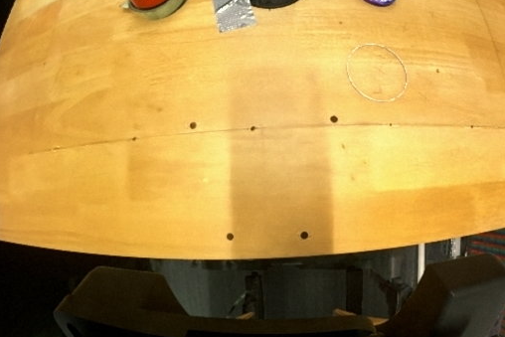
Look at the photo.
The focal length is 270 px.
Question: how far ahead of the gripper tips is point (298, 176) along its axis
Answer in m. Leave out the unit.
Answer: 0.165

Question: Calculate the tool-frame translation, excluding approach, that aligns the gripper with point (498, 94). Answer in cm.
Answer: right: 31.5; up: 14.0

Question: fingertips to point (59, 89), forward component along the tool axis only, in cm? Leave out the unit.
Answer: 21.1

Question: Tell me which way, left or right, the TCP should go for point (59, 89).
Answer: left

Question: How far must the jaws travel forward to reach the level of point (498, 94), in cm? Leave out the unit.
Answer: 21.8

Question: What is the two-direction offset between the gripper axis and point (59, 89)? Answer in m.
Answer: left: 0.347; up: 0.151

